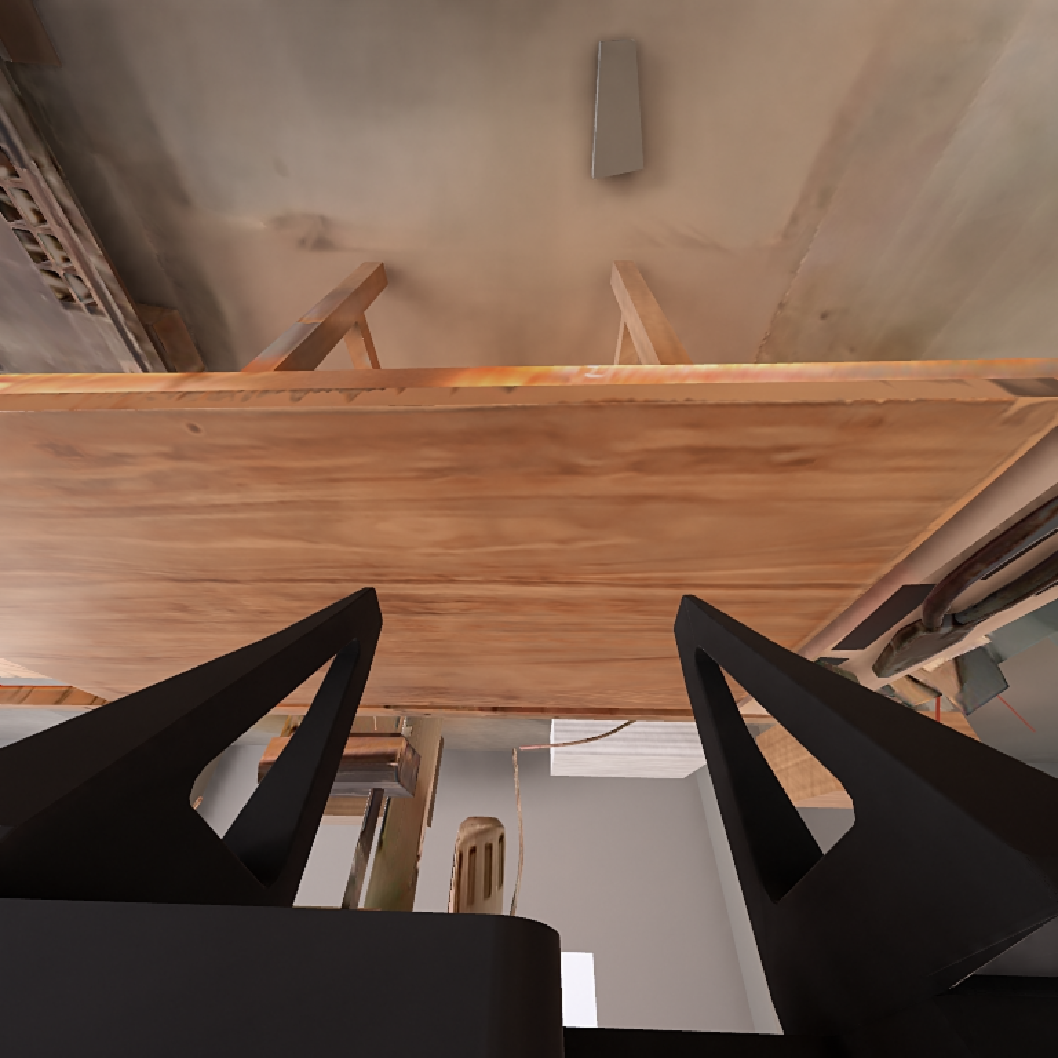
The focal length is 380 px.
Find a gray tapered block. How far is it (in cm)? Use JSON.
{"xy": [626, 154], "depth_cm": 64.7}
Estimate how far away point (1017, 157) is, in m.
0.665
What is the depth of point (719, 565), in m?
0.203
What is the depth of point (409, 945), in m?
0.031
